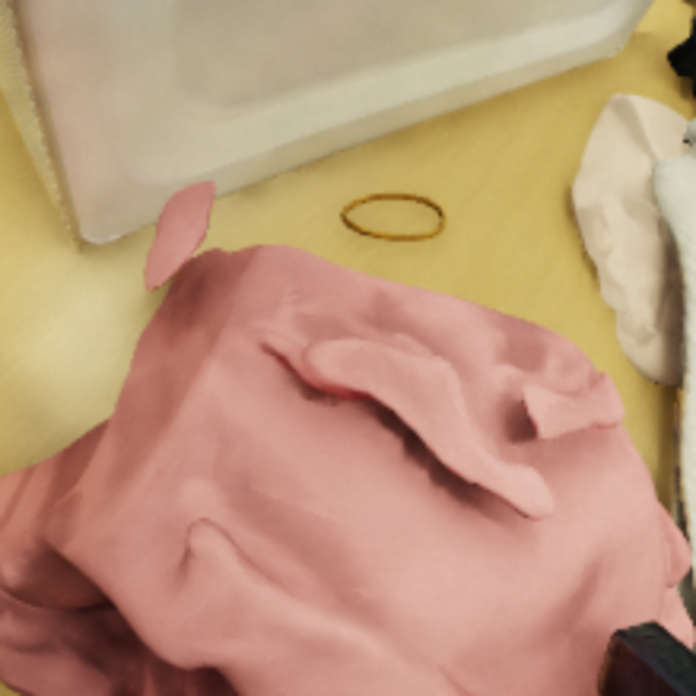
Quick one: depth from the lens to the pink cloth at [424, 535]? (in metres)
roughly 0.072 m
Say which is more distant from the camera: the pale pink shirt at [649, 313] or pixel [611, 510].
the pale pink shirt at [649, 313]
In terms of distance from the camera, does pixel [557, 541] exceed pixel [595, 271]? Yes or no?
no
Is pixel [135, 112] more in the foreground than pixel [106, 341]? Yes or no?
yes
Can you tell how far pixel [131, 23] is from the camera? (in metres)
roughly 0.120 m
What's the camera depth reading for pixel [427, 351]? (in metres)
roughly 0.092 m
